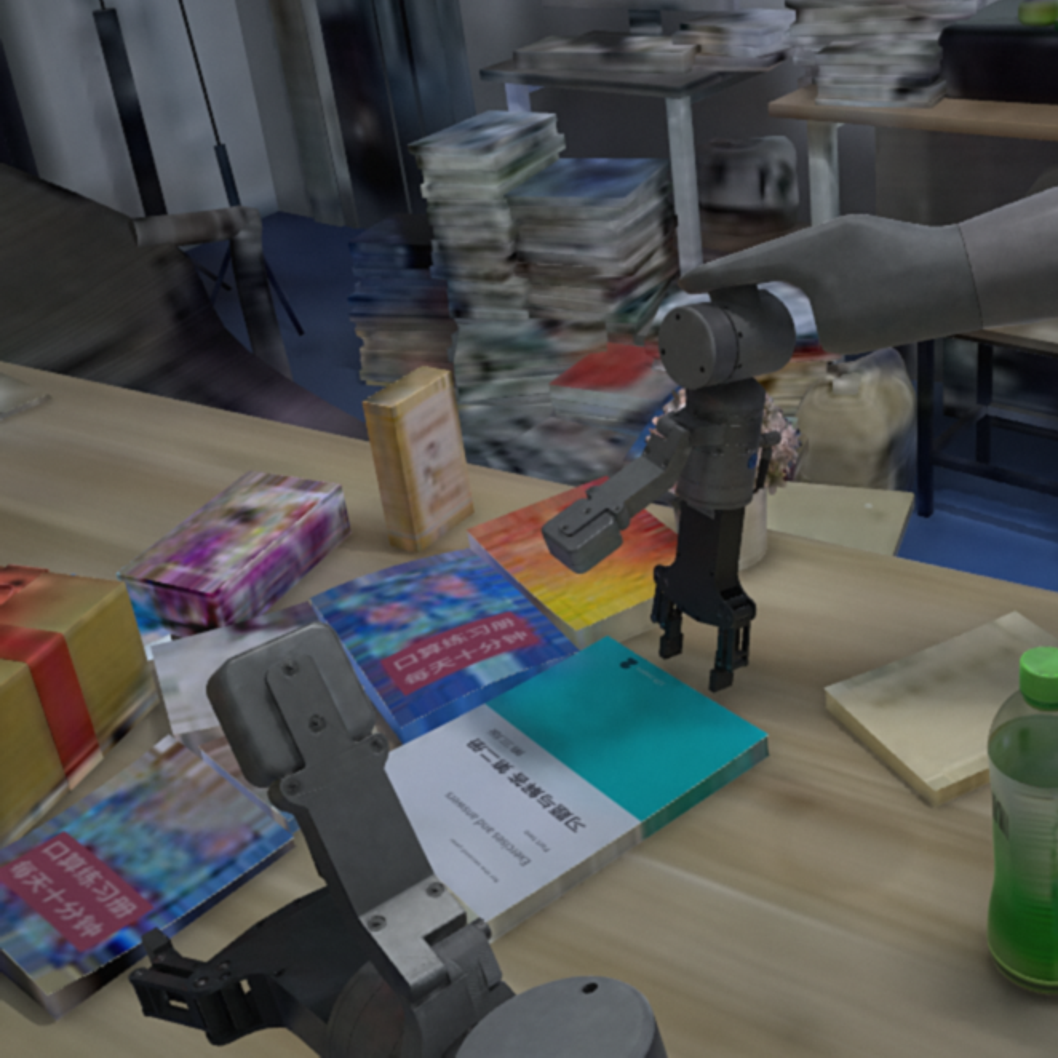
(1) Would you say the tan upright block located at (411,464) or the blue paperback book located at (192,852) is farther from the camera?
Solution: tan upright block
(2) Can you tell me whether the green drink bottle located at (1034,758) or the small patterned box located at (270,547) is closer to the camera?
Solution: green drink bottle
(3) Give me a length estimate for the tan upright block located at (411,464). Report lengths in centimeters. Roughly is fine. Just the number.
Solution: 16
